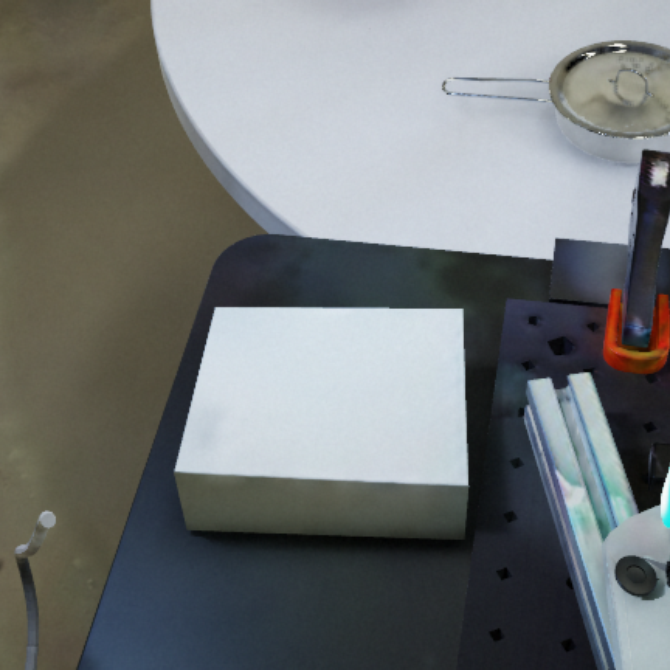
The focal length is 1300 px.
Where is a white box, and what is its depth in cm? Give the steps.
Position in the image: (383, 462)
Endpoints: (187, 421), (466, 424)
Span in pixels = sqrt((466 - 187)^2 + (424 - 421)^2) = 279 px
Real span: about 10.7 cm
Depth = focal length * real span / span in pixels = 1300 * 10.7 / 279 = 49.9 cm
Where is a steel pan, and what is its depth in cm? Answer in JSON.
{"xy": [594, 145], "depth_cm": 81.1}
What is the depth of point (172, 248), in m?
1.849
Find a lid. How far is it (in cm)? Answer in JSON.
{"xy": [597, 93], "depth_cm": 82.3}
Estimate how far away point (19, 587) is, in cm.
149.5
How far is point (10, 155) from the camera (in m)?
2.008
